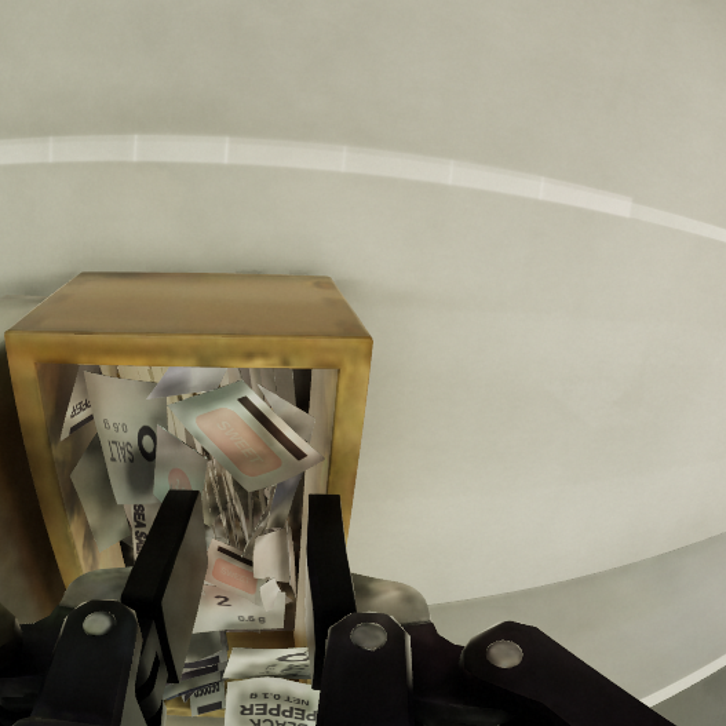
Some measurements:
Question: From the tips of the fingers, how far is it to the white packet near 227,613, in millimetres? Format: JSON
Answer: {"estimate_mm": 70}

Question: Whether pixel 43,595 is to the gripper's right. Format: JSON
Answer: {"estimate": false}

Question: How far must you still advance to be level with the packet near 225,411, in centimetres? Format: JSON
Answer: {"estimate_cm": 1.5}

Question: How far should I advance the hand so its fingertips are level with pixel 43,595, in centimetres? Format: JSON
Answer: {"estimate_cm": 1.3}

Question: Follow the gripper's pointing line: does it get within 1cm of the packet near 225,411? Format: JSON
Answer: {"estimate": false}

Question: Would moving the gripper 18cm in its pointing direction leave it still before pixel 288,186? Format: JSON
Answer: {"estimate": false}

